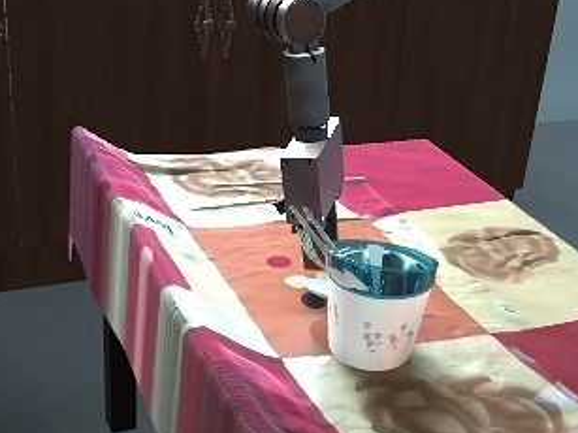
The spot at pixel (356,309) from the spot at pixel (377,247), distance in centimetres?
7.5 centimeters
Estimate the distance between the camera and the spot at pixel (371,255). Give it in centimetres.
111.5 centimeters
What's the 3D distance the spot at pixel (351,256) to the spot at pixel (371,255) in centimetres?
9.1 centimeters
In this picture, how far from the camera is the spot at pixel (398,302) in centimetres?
110.7 centimeters
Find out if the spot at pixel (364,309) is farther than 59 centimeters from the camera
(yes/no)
yes
